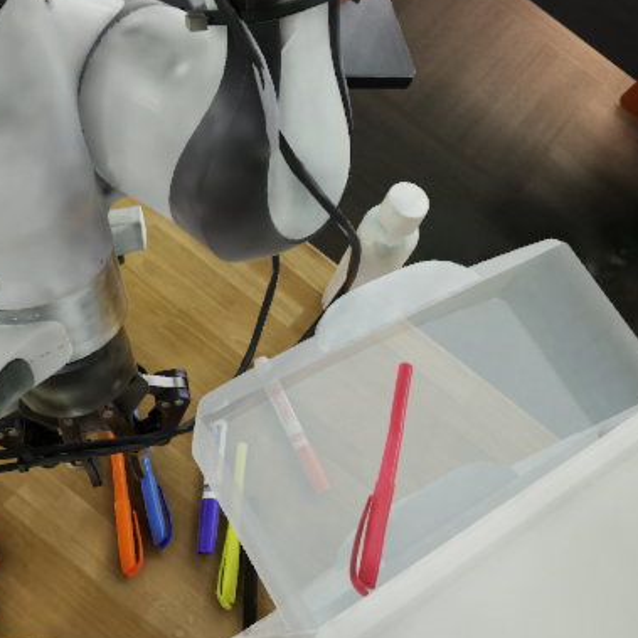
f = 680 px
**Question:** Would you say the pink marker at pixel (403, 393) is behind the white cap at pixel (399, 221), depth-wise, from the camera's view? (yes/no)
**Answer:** No

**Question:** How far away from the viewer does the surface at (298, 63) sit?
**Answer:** ~28.9 cm

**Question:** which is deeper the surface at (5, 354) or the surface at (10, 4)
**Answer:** The surface at (5, 354)

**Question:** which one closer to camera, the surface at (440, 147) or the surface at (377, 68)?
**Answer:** The surface at (377, 68)

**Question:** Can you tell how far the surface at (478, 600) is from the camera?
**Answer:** ~28.2 cm

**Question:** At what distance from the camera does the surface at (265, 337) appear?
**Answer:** ~65.2 cm

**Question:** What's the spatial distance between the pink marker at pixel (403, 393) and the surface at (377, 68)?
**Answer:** ~56.6 cm

